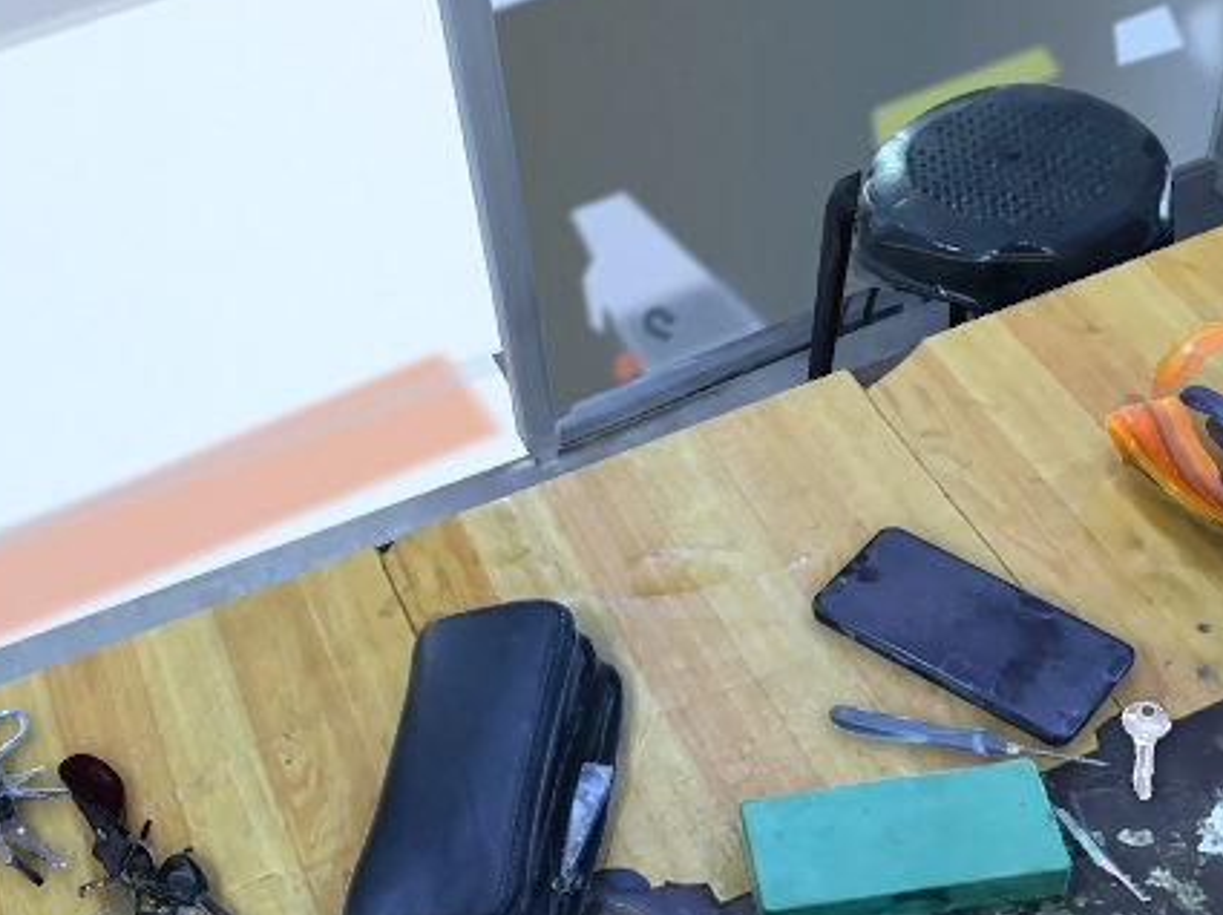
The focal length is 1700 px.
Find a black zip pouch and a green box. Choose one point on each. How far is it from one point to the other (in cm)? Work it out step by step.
Black zip pouch: pixel (502, 706), depth ≈ 88.9 cm
Green box: pixel (933, 827), depth ≈ 83.4 cm
Offset in the image plane ≈ 22.0 cm
Depth offset = 88.9 - 83.4 = 5.5 cm
Distance = sqrt(offset in the image plane^2 + depth offset^2) = sqrt(22.0^2 + 5.5^2) = 22.7 cm
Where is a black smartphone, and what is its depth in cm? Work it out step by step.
Location: (1037, 654)
Edges: (840, 569), (1104, 701)
Apparent size = sqrt((1104 - 840)^2 + (701 - 569)^2) = 295 px
Actual size ≈ 16.3 cm
Depth = focal length * actual size / apparent size = 1700 * 16.3 / 295 = 93.9 cm
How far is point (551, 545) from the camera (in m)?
1.030
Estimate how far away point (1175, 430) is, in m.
0.916
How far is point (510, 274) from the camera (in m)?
2.118
